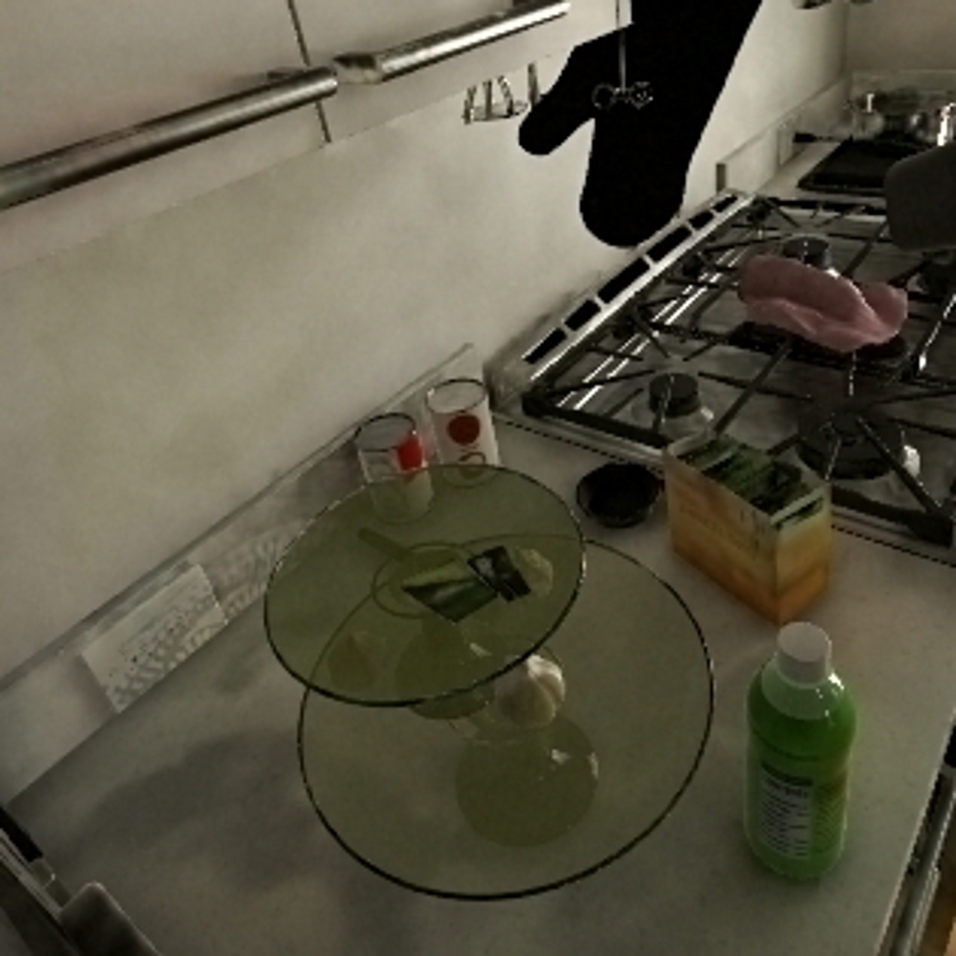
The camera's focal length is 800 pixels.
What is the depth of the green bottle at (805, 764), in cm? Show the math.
True size ≈ 6.6 cm
Opposite edges: (744, 764), (849, 764)
Size in the image = 849 - 744 = 105 px
Depth = focal length · true size / size in the image = 800 · 6.6 / 105 = 50.3 cm
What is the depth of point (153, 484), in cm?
74.9
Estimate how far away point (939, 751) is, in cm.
60.8
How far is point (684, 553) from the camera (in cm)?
80.5
